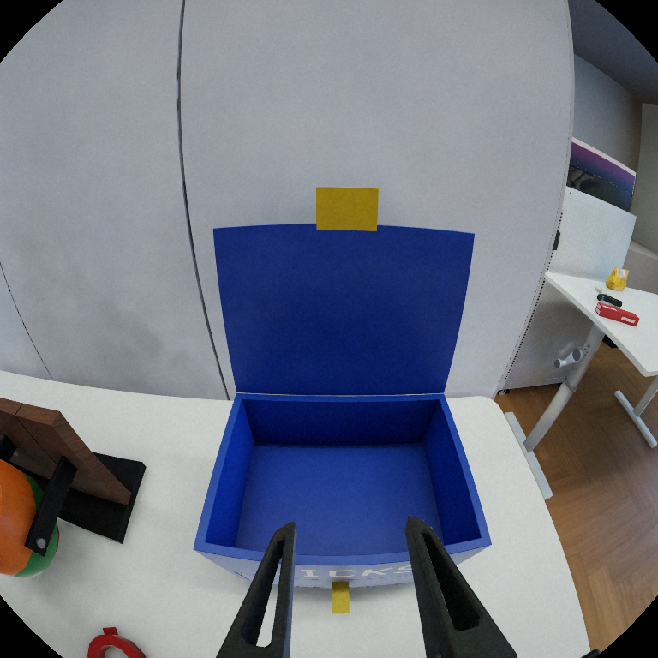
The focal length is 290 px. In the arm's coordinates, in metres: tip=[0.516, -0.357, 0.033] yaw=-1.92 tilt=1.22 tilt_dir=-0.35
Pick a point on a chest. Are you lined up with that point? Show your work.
Chest: at (352, 283)
Spot straight below the gripper: (341, 571)
Offset right in the picture ≈ 0.005 m
Offset up in the picture ≈ 0.130 m
Picture right, in the arm's axes = (cos(yaw), sin(yaw)) = (cos(-1.92), sin(-1.92)) = (-0.342, -0.940)
Picture up, in the arm's axes = (-sin(yaw), cos(yaw)) = (0.940, -0.342)
Move = offset right · picture right + offset up · picture up = 0.005 · (-0.342, -0.940) + 0.130 · (0.940, -0.342) = (0.120, -0.049) m
New position = tip + move = (0.516, -0.357) + (0.120, -0.049) = (0.636, -0.406) m
Distance to move = √(0.120² + (-0.049)²) = 0.130 m
Lined up (within 0.02 m)? 0.130 ≥ 0.02, so no
